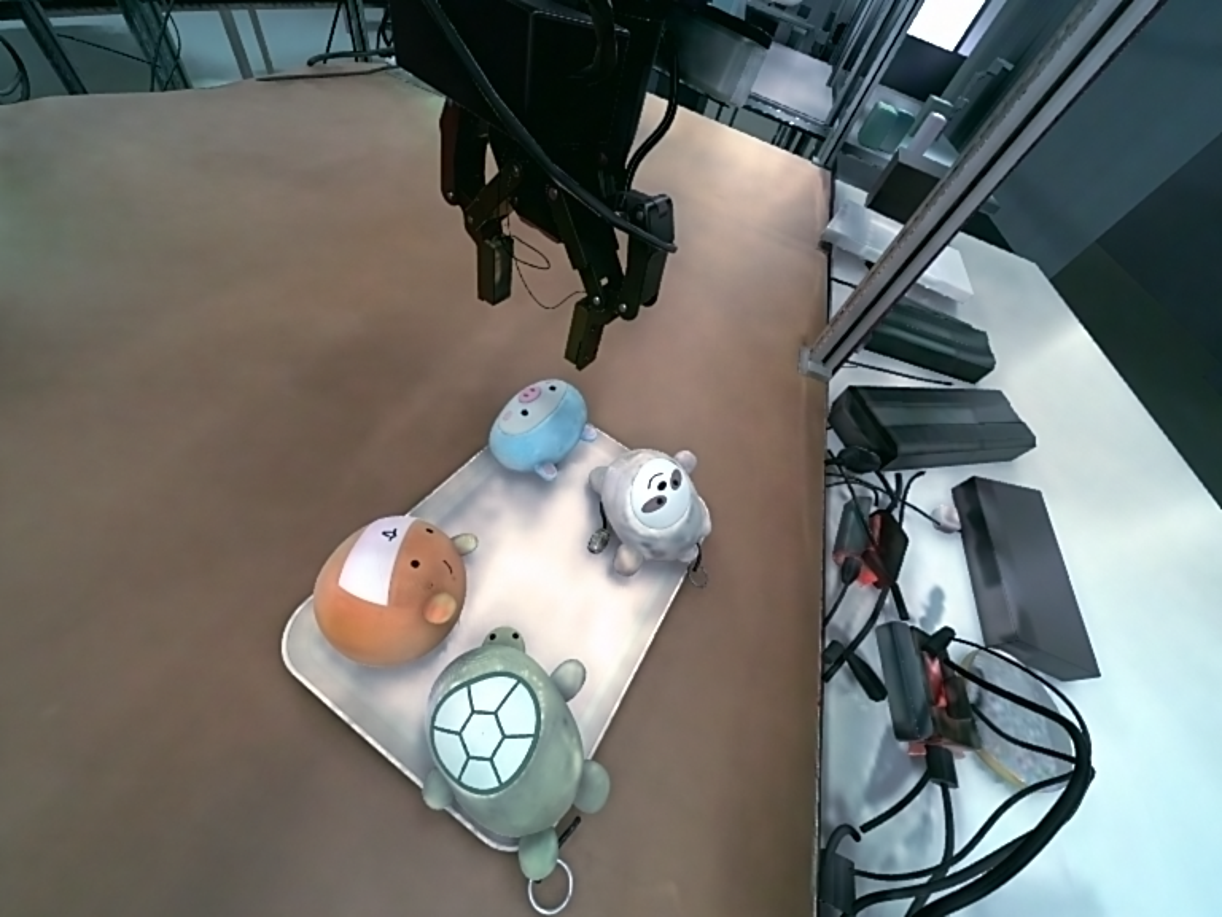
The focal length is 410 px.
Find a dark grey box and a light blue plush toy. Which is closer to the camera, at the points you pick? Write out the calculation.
Dark grey box: pixel (1036, 578), depth: about 45.7 cm
Light blue plush toy: pixel (551, 416), depth: about 36.7 cm
Comparison: 36.7 < 45.7
Answer: light blue plush toy
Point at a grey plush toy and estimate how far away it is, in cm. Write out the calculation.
Location: (640, 481)
Edge pixels: (648, 560), (651, 449)
Size in the image = sqrt((651 - 648)^2 + (560 - 449)^2) = 111 px
Actual size: about 9.5 cm
Depth = focal length * actual size / size in the image = 410 * 9.5 / 111 = 35.1 cm
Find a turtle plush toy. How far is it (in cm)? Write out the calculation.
Location: (492, 691)
Edge pixels: (425, 732), (605, 800)
Size in the image = sqrt((605 - 425)^2 + (800 - 732)^2) = 192 px
Actual size: about 11.0 cm
Depth = focal length * actual size / size in the image = 410 * 11.0 / 192 = 23.5 cm
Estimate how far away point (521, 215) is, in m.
0.240
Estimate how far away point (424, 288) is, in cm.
53.1
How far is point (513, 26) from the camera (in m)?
0.131
